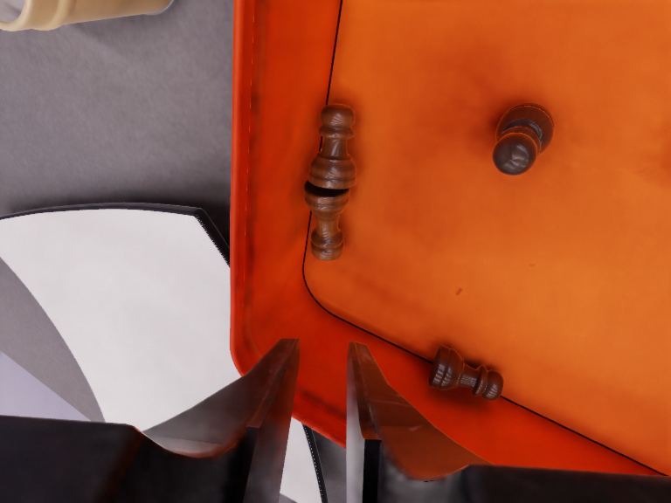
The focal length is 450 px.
depth from camera for the dark chess rook at pixel (326, 237)
Tell me briefly.
Answer:
The depth is 17.7 cm.
Please report the distance between the lens and the point at (581, 318). Tell me briefly.
Answer:
Maybe 15.8 cm.
Does the dark chess pawn at pixel (330, 175) or the point at (176, 411) sit farther from the camera? Tell me briefly.
Answer:
The point at (176, 411) is deeper.
For the log: distance between the dark chess pawn at pixel (330, 175) and the dark chess rook at pixel (326, 237)? Tell me briefly.
Answer:
Straight line: 3.0 cm.
Please report how much more distance separates the camera from the point at (28, 262) than from the point at (327, 26). Tell me briefly.
Answer:
The point at (28, 262) sits 16.3 cm further back.
